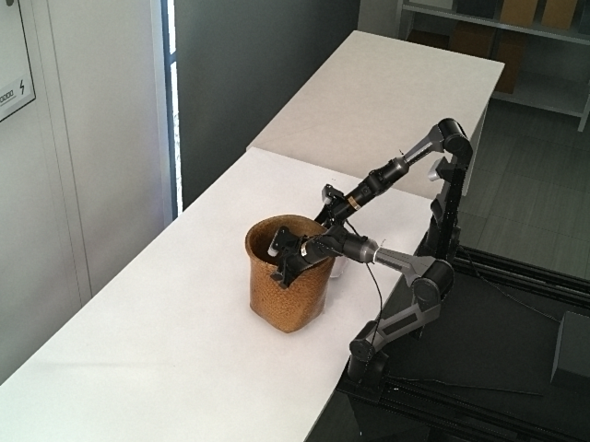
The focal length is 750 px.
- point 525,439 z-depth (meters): 1.85
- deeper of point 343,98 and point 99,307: point 343,98
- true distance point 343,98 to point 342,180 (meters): 0.62
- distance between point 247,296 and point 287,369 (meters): 0.30
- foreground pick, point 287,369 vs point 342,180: point 287,369
